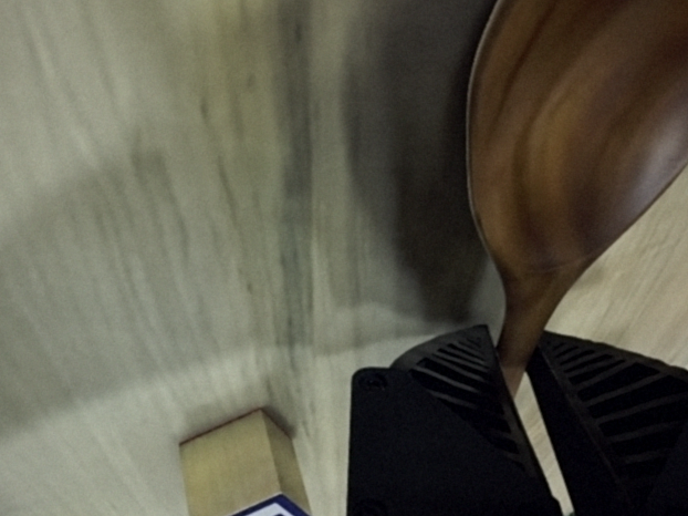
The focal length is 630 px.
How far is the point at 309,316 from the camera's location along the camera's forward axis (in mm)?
177

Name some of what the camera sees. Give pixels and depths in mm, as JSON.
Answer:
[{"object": "wooden block", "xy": [248, 493], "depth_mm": 186}]

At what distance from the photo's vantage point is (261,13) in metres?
0.112

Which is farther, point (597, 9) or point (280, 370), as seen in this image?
point (280, 370)

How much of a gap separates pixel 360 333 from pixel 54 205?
95 millimetres

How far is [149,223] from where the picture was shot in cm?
13.8

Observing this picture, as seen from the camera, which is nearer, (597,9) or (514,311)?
(597,9)

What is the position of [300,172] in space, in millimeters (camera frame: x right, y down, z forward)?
(-9, -19, 140)

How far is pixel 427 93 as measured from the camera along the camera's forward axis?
135mm

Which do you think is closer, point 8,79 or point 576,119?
point 8,79

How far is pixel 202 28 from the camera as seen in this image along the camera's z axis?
111mm

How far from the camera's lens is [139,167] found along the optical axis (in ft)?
0.417

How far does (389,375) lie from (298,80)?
0.226ft

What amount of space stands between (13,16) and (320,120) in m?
0.056

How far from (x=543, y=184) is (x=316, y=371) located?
0.094 metres

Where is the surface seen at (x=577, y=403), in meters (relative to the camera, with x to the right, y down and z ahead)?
(0.060, 0.037, 0.160)

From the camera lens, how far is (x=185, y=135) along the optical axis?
0.125m

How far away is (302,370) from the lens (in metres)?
0.196
